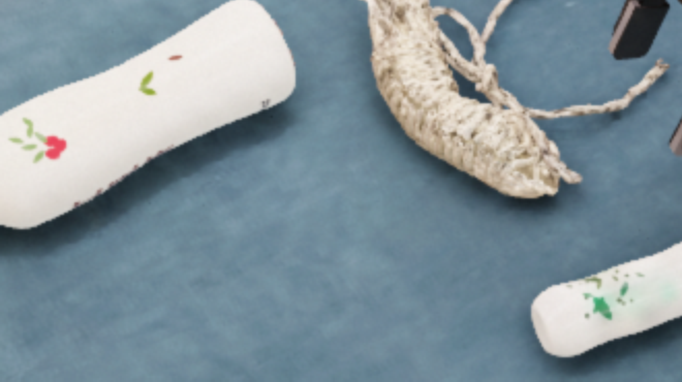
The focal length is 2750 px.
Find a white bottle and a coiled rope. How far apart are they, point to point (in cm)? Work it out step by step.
White bottle: at (112, 120), depth ≈ 149.8 cm
Coiled rope: at (401, 27), depth ≈ 157.0 cm
Offset across the image ≈ 16.2 cm
Depth offset = 157.0 − 149.8 = 7.2 cm
Total distance = √(offset across the image² + depth offset²) = √(16.2² + 7.2²) = 17.7 cm
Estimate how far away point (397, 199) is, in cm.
153.4
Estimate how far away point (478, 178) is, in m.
1.54
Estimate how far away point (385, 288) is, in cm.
149.4
